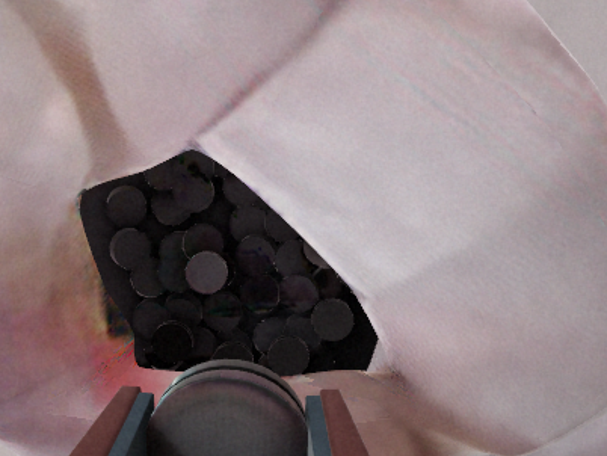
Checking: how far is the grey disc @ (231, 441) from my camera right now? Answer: 112 mm
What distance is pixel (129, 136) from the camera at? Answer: 261 mm
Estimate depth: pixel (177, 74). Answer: 221 mm
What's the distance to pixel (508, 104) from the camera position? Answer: 162 mm
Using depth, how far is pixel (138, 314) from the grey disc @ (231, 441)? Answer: 393 mm
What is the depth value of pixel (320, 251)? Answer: 273 mm
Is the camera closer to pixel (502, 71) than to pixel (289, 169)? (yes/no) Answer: Yes
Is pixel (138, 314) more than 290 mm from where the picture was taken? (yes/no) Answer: Yes
